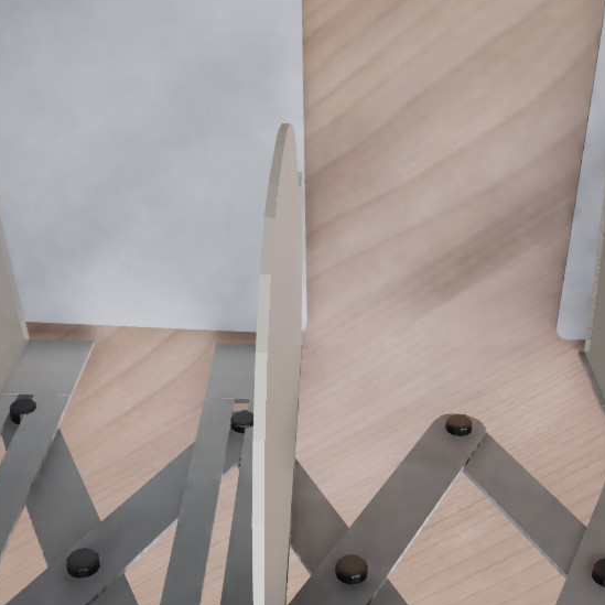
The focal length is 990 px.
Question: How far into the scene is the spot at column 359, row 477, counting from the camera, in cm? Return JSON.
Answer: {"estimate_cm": 31.0}

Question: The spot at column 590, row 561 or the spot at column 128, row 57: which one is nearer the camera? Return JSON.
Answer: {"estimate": "spot at column 590, row 561"}

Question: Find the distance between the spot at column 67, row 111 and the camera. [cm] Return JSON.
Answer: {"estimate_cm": 25.5}

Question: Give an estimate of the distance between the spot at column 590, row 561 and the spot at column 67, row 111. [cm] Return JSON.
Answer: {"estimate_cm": 16.6}

